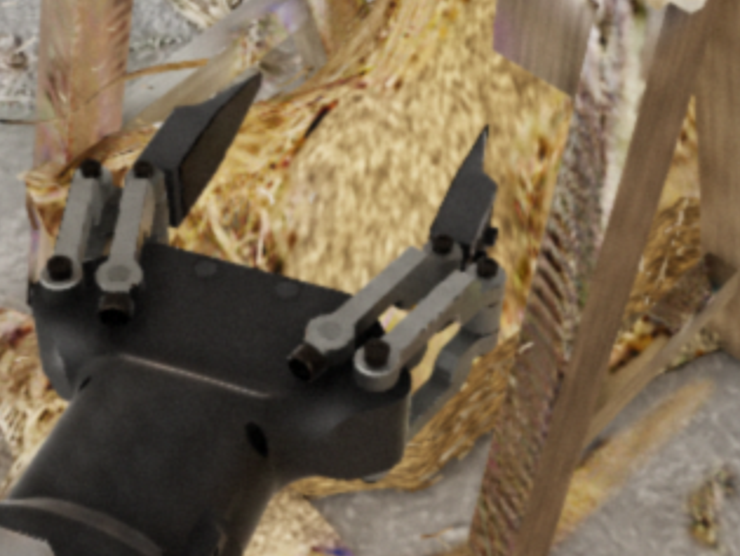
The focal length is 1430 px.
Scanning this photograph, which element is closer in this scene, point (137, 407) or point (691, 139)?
point (137, 407)

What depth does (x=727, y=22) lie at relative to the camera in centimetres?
67.2

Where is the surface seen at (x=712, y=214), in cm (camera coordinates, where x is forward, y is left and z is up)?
(84.5, -20.1, 3.7)

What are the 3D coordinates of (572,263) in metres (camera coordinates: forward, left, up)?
(0.689, -0.097, 0.007)

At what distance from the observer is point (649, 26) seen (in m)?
0.599

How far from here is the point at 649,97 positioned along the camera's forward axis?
62.3 cm

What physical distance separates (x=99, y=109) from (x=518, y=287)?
0.963 feet

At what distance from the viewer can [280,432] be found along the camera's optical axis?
30.9 centimetres

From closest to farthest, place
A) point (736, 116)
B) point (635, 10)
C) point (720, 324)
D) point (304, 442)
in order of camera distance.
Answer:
point (304, 442) < point (635, 10) < point (736, 116) < point (720, 324)

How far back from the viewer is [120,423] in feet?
0.950

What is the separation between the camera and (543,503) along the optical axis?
82.0cm

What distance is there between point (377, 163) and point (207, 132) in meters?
0.433

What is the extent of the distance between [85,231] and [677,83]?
0.366 m

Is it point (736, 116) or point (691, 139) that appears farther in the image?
point (691, 139)

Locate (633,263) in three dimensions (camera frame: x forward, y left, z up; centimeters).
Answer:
(72.0, -13.2, 0.7)

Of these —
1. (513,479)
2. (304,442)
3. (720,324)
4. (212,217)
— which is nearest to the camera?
(304,442)

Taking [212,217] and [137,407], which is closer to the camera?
[137,407]

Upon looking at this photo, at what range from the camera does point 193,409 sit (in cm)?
29.5

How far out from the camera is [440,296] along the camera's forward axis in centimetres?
32.9

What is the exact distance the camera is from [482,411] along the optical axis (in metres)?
0.912

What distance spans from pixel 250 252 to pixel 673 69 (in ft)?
1.003

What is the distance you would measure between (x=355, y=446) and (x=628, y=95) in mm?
343

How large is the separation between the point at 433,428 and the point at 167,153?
51.1 cm
